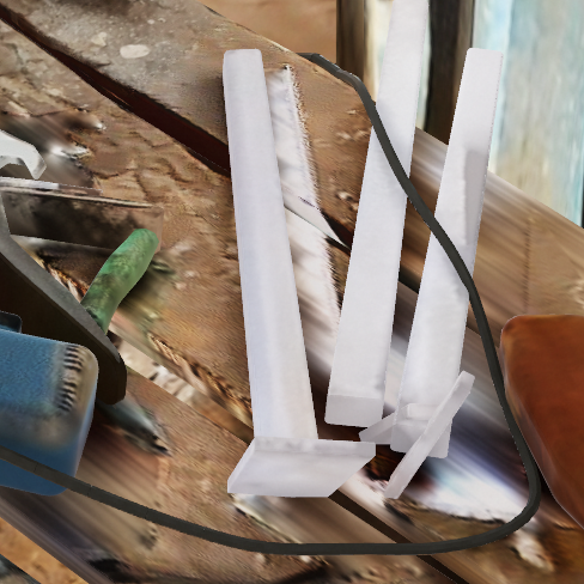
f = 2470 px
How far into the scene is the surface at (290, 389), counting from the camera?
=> 168 cm
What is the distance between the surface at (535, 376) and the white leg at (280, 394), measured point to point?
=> 18 cm
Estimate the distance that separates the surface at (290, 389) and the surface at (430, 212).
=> 20 cm
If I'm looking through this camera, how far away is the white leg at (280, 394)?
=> 168 cm
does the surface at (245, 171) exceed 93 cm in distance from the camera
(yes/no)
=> yes
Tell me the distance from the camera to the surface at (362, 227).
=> 181 cm
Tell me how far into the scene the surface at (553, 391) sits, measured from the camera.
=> 169 cm
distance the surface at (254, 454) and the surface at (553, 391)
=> 22 cm
